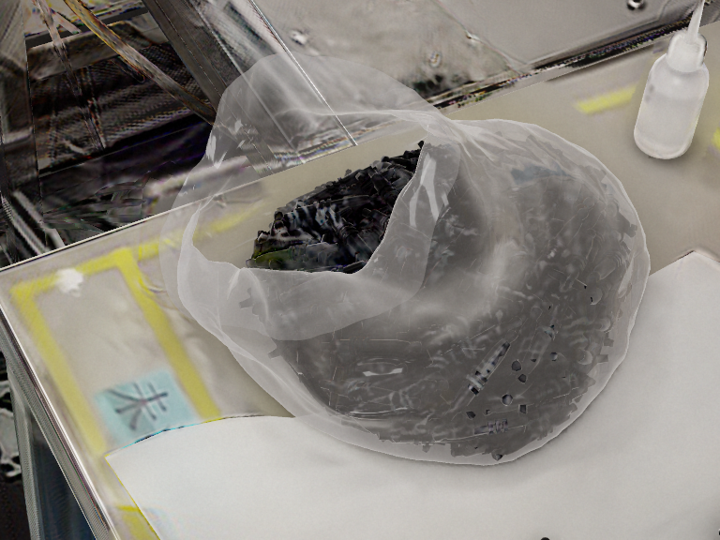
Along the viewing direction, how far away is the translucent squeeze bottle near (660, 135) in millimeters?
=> 1116 millimetres
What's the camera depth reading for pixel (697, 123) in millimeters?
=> 1125 millimetres
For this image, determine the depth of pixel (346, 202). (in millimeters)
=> 1040 millimetres
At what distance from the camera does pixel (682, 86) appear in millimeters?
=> 1087 millimetres
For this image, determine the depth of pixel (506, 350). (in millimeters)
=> 954 millimetres
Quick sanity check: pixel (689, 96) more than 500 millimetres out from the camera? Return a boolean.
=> true
